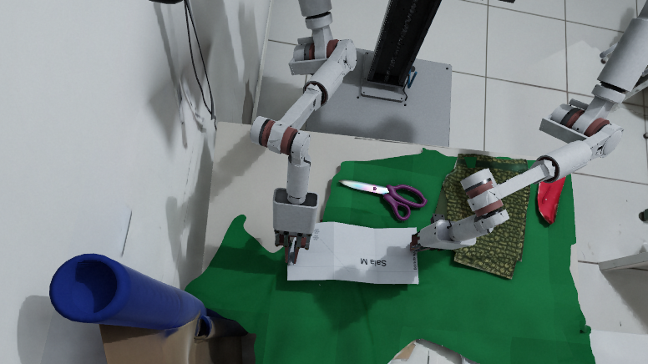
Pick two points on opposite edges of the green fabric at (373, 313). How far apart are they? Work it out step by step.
Real size ≈ 83.5 cm
Edges: (245, 329), (575, 288)
Size in pixels = √((575 − 245)² + (329 − 288)²) = 333 px
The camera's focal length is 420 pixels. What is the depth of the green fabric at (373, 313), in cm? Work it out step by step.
Distance = focal length × real size ÷ size in pixels = 420 × 83.5 ÷ 333 = 105.3 cm
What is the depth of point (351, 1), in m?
2.193
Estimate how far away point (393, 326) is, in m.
1.008
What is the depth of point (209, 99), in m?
1.115
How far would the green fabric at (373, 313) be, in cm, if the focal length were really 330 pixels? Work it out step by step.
Distance = focal length × real size ÷ size in pixels = 330 × 83.5 ÷ 333 = 82.7 cm
